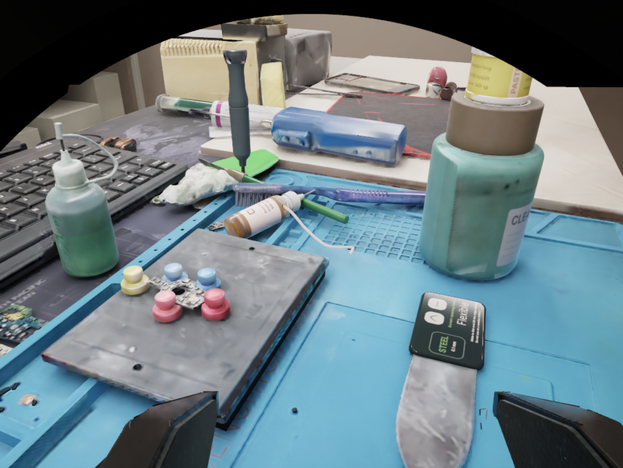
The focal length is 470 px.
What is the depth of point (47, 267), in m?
0.297
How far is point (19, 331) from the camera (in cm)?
23.8
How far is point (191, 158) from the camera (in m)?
0.472
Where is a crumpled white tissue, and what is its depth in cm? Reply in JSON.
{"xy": [204, 187], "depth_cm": 35.8}
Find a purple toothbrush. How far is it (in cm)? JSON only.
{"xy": [353, 194], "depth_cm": 36.0}
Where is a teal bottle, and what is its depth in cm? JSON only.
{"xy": [494, 210], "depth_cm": 26.2}
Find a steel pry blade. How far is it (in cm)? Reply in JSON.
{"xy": [441, 357], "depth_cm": 22.5}
